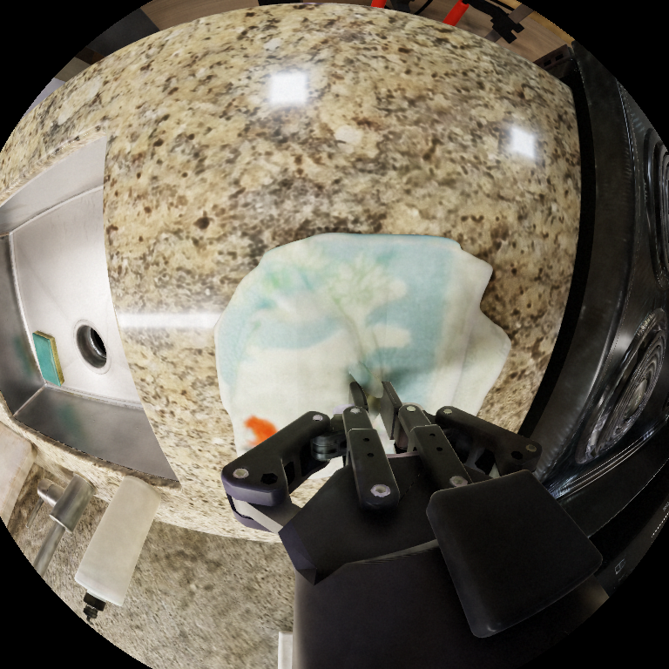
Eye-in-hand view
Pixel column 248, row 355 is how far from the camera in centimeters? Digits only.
14.9

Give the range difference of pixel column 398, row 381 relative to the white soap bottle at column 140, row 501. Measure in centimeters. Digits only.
-3.6

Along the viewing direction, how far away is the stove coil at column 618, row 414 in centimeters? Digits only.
15.8

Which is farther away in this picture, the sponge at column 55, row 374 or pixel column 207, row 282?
sponge at column 55, row 374

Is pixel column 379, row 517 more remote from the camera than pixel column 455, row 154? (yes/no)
no

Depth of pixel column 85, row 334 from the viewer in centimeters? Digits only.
35.6

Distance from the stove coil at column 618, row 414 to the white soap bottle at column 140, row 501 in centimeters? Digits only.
57.2

